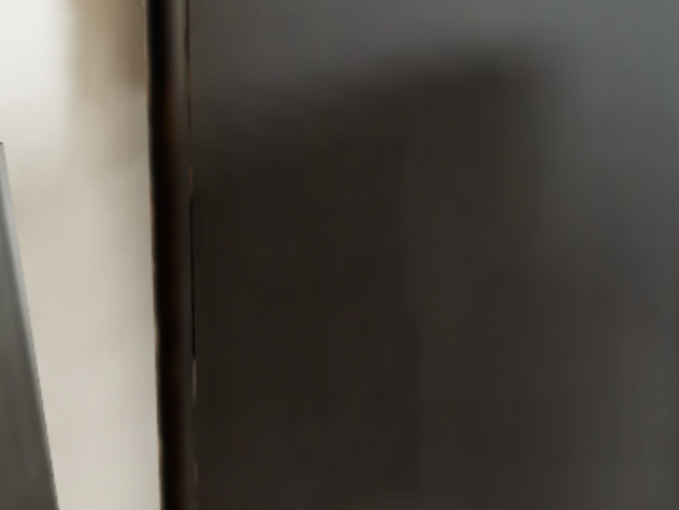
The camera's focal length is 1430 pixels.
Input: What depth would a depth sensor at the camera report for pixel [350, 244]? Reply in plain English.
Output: Around 9.5 cm.
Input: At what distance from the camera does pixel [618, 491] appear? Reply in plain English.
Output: 9.8 cm.
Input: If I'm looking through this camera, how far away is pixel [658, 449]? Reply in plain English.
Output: Pixel [658, 449] sits about 9.6 cm away.
